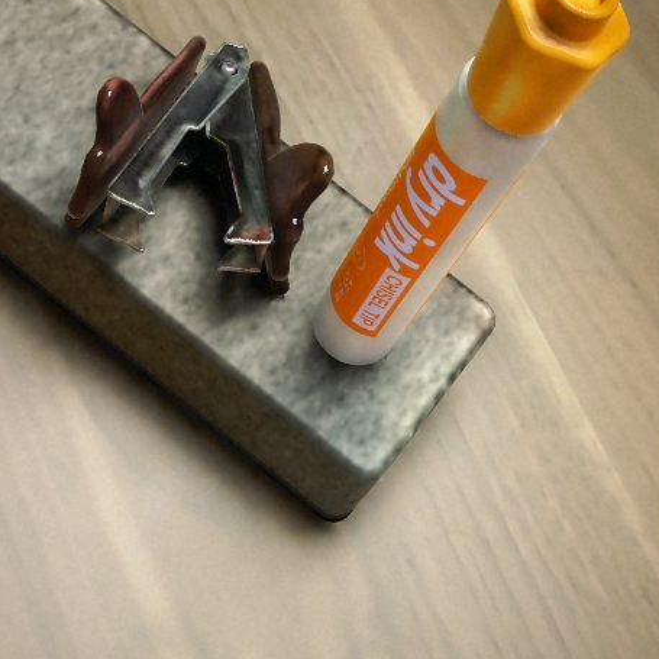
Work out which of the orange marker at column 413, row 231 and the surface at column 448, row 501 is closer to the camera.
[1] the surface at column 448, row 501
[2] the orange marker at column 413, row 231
2
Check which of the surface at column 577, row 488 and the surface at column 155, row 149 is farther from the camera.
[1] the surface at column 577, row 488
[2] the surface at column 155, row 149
1
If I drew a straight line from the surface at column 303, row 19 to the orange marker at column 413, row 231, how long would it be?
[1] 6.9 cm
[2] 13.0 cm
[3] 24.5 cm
2
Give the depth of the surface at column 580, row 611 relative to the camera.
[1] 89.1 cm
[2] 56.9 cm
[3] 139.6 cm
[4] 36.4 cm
4
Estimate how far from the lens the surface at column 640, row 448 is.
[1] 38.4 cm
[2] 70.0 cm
1
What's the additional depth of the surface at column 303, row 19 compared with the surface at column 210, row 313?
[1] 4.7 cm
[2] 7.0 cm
2
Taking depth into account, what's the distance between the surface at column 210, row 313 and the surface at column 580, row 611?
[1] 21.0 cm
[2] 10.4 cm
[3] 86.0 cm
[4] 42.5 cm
2
